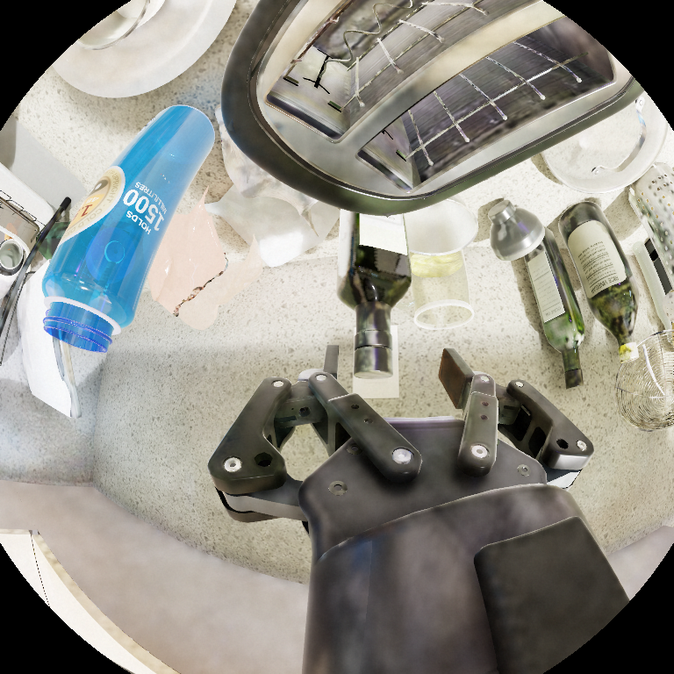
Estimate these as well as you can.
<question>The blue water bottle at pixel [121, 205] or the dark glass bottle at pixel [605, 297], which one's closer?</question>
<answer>blue water bottle</answer>
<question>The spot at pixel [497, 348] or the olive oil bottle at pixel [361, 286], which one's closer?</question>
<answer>olive oil bottle at pixel [361, 286]</answer>
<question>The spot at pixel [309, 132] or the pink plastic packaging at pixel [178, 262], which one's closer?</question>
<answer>spot at pixel [309, 132]</answer>
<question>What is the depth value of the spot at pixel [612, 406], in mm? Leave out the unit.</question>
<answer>277</answer>
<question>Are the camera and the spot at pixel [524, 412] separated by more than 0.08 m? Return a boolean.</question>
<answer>true</answer>
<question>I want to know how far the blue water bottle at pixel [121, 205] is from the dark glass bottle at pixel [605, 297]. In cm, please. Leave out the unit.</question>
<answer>54.5</answer>
